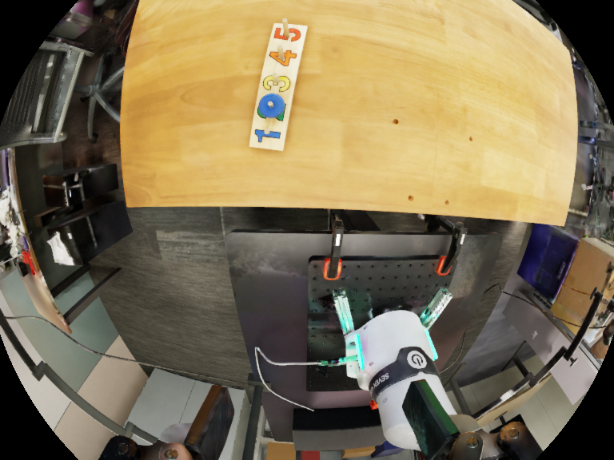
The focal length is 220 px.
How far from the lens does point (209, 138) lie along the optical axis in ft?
1.05

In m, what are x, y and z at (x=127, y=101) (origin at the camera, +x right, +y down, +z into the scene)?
(-0.350, -0.251, 0.283)

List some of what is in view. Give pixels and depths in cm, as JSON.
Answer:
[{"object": "wooden peg board", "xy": [286, 59], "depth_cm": 26.6}, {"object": "blue round block", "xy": [277, 101], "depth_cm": 28.1}]

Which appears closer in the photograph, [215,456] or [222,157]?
[215,456]

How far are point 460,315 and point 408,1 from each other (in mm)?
706

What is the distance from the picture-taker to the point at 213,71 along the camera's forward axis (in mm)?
278

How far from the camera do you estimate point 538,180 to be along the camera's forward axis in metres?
0.32

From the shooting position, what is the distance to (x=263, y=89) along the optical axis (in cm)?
28.3

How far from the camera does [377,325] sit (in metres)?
0.37

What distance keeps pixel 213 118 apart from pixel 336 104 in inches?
7.73

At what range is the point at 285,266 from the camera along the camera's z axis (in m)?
0.40

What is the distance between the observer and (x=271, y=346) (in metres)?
0.48

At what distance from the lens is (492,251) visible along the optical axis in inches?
15.23

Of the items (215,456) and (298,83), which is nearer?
(215,456)

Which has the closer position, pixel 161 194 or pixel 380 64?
pixel 380 64

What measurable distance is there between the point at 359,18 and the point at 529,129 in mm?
434

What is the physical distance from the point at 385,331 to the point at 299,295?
177 mm

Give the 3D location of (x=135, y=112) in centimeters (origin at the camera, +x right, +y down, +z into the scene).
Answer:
(-32.5, -22.3, 29.3)
